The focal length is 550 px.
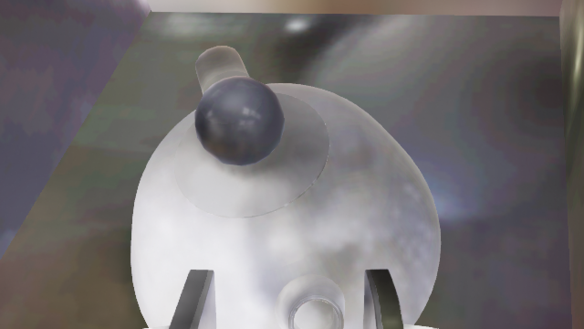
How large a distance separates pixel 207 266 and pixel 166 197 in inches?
1.22

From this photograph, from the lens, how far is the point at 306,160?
0.189 meters

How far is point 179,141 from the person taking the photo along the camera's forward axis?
21.2 centimetres

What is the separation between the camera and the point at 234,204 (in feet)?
0.601

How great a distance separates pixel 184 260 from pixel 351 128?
0.076 metres

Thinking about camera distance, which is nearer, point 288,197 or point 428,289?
point 288,197

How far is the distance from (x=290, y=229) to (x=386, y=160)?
0.047 m

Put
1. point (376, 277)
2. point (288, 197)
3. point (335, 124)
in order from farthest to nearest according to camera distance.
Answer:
point (335, 124) → point (288, 197) → point (376, 277)

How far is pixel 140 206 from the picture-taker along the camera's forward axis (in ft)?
0.679

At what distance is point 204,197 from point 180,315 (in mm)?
57

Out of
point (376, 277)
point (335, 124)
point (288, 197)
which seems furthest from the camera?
point (335, 124)

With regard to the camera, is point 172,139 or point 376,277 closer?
point 376,277

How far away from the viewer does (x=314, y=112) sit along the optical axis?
202 mm

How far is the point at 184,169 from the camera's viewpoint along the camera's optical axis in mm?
196

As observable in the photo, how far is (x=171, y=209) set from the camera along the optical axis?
19.4 centimetres

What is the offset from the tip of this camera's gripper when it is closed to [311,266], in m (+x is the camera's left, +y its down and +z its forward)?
(-0.008, -0.006, 0.013)

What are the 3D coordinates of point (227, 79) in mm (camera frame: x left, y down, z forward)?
(21, -28, 180)

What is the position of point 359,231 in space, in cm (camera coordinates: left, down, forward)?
(-2.3, 2.2, 18.4)

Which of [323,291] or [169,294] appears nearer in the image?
[323,291]

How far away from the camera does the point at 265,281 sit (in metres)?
0.178

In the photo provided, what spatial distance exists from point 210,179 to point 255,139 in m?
0.027

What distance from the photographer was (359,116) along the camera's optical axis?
212mm

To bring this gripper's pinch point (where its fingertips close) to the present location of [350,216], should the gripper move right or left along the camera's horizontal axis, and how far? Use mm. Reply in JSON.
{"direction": "right", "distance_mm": 21}

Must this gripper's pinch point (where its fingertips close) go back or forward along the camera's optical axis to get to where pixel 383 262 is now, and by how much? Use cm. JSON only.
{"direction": "forward", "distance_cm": 2.5}

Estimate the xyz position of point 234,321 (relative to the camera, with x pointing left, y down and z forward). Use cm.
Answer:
(1.9, 5.2, 18.5)

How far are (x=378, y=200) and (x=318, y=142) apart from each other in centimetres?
2.9

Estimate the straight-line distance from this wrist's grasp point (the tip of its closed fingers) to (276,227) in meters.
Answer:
0.024
